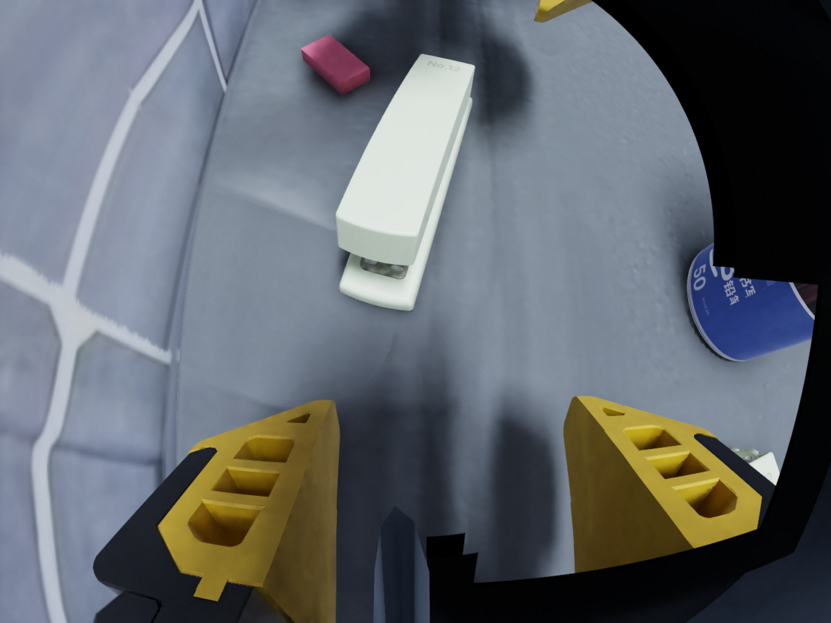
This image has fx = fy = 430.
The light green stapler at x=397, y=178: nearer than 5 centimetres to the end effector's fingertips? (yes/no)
no
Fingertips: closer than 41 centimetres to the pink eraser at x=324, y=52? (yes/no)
yes
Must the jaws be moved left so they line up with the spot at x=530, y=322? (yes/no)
no
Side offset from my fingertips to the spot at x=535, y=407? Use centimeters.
About 3.8 centimetres right, I think.
